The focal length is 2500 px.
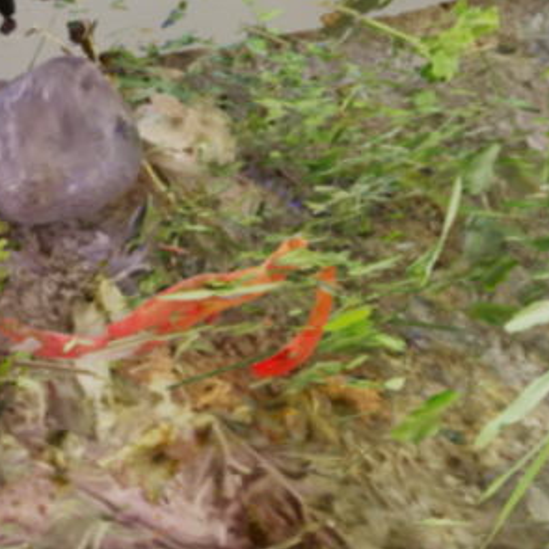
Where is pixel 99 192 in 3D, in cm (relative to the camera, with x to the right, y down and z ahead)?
(-13.4, -6.3, 191.7)

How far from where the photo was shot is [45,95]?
192.1cm

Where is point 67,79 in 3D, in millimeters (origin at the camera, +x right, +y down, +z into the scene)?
(-159, -150, 1927)

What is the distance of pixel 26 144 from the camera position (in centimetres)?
191.2

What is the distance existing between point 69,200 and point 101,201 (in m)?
0.034

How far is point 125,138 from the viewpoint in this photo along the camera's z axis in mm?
1922

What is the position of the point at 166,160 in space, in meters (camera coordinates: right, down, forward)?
(-0.085, -0.090, 1.974)

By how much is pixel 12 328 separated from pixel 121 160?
0.174 meters

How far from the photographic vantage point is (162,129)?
6.519ft

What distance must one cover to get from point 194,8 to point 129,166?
28.0 cm

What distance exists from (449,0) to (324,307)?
1.962 ft

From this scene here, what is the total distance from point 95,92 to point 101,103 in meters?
0.011

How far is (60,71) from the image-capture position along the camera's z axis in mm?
1928

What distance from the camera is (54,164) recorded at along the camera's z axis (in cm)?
190.8

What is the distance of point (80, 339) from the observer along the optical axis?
184.5cm

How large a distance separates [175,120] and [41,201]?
0.156 m

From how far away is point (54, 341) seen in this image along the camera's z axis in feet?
6.009

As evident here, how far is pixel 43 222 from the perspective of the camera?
193.5 centimetres
